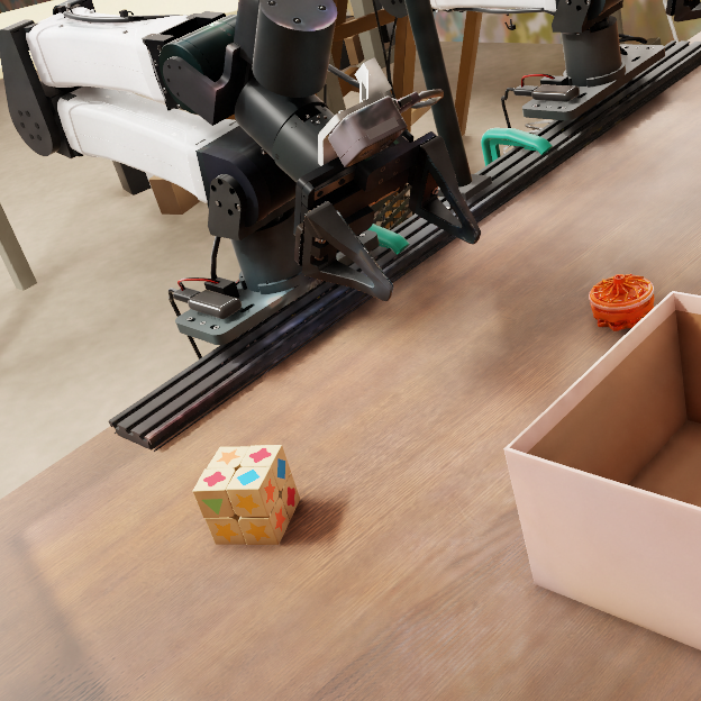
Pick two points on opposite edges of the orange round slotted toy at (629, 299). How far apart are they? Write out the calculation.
Real size ≈ 5.1 cm
Edges: (590, 308), (653, 294)
Size in the image = √((653 - 590)² + (308 - 294)²) = 65 px
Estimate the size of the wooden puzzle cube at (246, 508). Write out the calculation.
Real size ≈ 6.7 cm
Edges: (246, 447), (246, 543)
Size in the image = 543 - 447 = 96 px
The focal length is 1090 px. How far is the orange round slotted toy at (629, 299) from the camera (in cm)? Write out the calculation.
Distance from the camera = focal length × real size / size in the image = 1090 × 5.1 / 65 = 85.5 cm
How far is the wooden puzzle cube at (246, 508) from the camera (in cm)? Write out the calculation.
Distance from the camera = focal length × real size / size in the image = 1090 × 6.7 / 96 = 76.1 cm
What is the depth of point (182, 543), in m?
0.777
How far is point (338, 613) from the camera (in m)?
0.681
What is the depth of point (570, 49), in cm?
121.3
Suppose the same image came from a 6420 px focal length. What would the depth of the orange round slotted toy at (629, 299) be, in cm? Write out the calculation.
Distance from the camera = focal length × real size / size in the image = 6420 × 5.1 / 65 = 503.7 cm
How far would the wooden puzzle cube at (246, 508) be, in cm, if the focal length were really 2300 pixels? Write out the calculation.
Distance from the camera = focal length × real size / size in the image = 2300 × 6.7 / 96 = 160.5 cm
